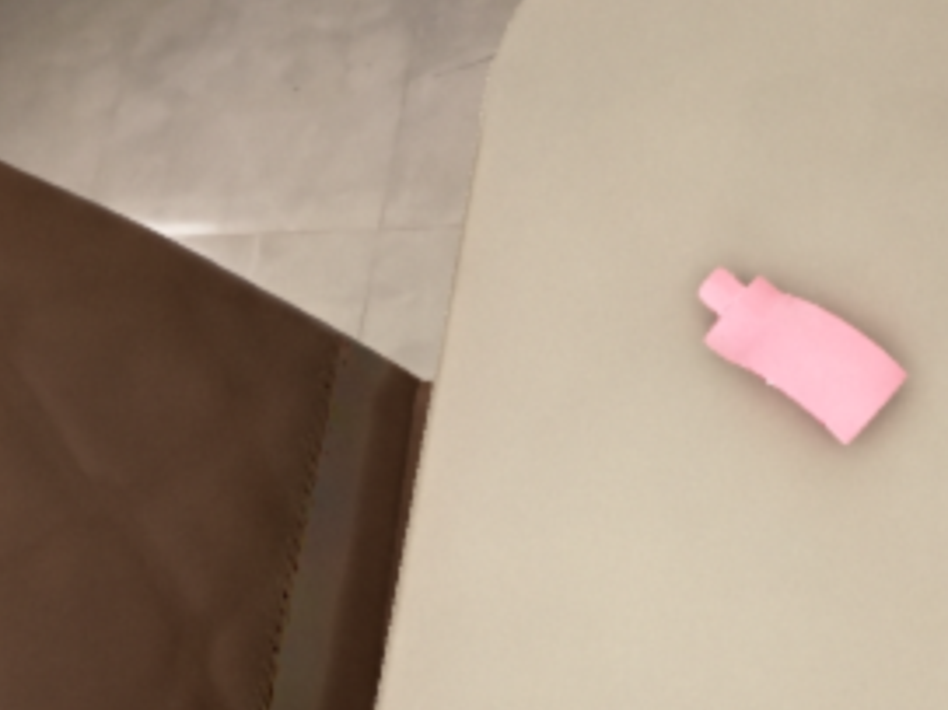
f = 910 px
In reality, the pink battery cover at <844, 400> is 2.8 cm wide.
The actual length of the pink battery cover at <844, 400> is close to 6.6 cm.
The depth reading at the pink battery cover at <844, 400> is 27.6 cm.
